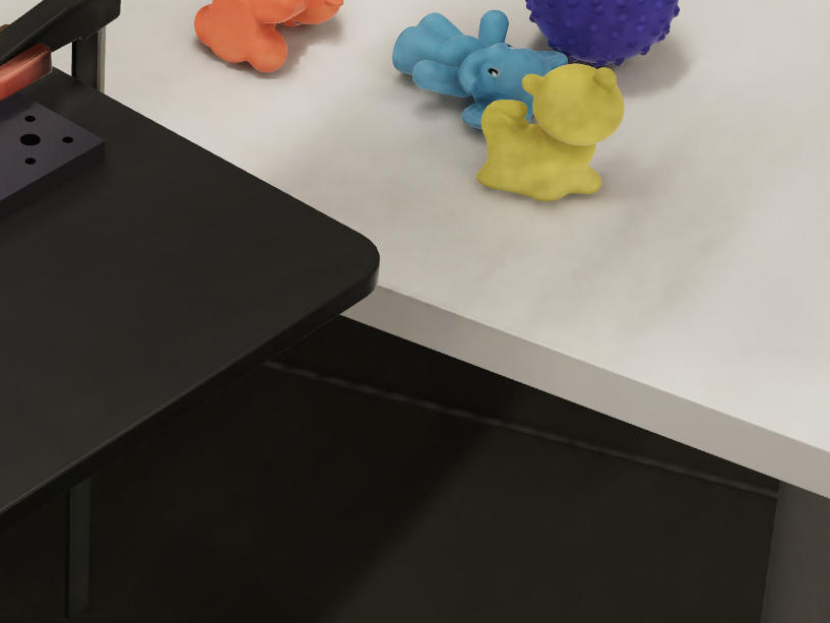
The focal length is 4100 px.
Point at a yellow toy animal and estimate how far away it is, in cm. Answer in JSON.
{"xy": [547, 164], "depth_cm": 212.3}
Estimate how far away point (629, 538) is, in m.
2.90
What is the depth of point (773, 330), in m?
2.05
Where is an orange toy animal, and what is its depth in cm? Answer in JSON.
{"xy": [236, 29], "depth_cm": 222.6}
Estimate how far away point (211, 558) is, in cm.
286.2
